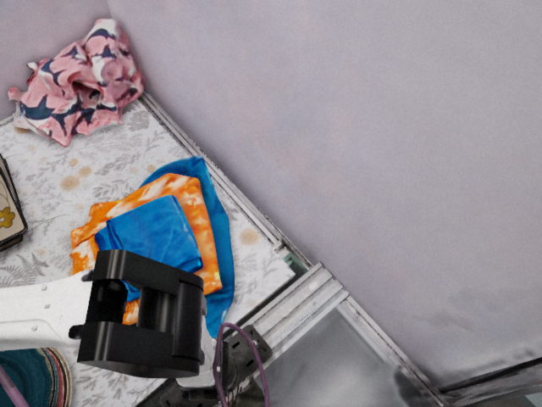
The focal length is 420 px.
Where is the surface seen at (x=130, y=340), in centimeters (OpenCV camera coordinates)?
(-11.2, 10.9, 33.9)

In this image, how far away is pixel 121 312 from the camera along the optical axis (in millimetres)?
382

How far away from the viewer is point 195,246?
77.9 cm

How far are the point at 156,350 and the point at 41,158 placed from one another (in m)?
0.764

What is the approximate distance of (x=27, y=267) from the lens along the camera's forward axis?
82.8cm

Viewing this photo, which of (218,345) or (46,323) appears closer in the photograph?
(46,323)

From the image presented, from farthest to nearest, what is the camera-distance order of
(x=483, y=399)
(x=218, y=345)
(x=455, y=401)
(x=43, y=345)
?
(x=455, y=401)
(x=483, y=399)
(x=218, y=345)
(x=43, y=345)

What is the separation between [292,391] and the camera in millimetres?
754

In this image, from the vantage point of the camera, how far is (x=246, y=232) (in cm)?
89.6

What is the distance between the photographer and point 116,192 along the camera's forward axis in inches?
36.33

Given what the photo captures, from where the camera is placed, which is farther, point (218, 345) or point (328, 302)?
point (328, 302)

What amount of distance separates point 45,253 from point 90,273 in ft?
1.885

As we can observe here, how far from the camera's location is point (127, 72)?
3.301 feet

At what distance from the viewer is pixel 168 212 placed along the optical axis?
0.807 m

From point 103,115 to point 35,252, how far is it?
1.113ft

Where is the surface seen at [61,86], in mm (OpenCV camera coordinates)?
(-450, -252, 910)

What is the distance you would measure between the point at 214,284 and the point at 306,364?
0.729 feet
